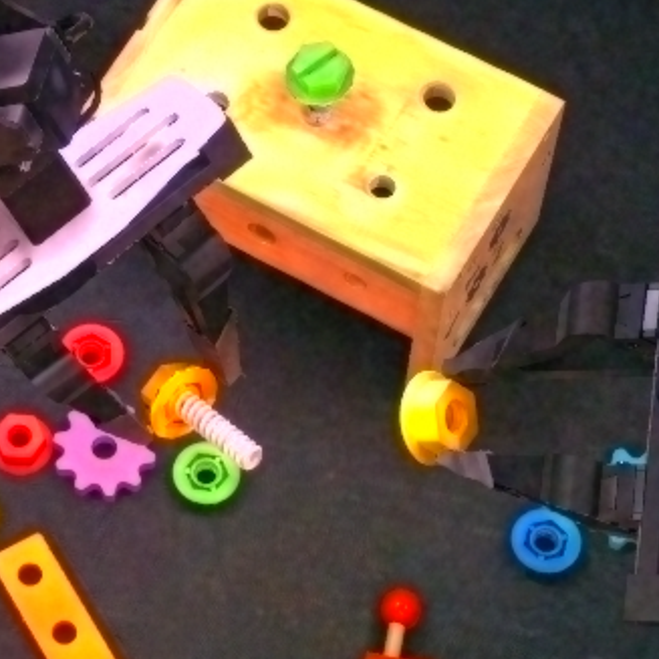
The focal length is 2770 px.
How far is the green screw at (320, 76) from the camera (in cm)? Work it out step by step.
Real size: about 3.1 cm
Edges: (300, 101), (342, 51)
Apparent size = sqrt((342 - 300)^2 + (101 - 51)^2) = 65 px
Depth = focal length * real size / apparent size = 2770 * 3.1 / 65 = 132.1 cm
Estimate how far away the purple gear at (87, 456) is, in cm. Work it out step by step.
Real size: about 5.1 cm
Edges: (52, 440), (140, 482)
Apparent size = sqrt((140 - 52)^2 + (482 - 440)^2) = 98 px
Depth = focal length * real size / apparent size = 2770 * 5.1 / 98 = 144.2 cm
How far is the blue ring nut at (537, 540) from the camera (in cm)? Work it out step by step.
Real size: about 3.4 cm
Edges: (512, 540), (580, 540)
Apparent size = 580 - 512 = 68 px
Depth = focal length * real size / apparent size = 2770 * 3.4 / 68 = 138.5 cm
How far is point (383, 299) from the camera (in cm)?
138.6
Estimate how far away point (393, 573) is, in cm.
140.7
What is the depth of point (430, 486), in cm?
142.7
